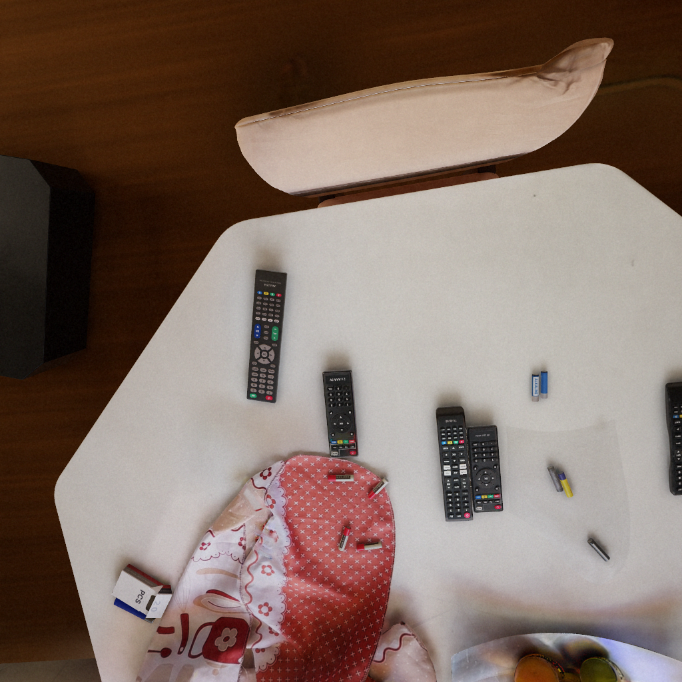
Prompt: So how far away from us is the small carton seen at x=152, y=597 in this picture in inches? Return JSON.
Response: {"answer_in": 36.8}

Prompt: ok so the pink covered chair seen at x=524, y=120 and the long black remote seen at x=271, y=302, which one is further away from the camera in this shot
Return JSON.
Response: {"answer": "long black remote"}

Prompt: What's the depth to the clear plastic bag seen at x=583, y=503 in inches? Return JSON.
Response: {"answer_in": 32.7}

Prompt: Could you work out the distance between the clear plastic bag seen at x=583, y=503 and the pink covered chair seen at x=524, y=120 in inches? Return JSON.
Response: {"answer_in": 23.1}

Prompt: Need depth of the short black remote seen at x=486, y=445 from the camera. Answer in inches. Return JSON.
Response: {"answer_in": 32.3}

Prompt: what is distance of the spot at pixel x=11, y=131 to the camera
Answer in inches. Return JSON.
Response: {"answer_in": 63.3}

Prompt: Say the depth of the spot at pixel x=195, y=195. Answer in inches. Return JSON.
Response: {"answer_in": 62.5}

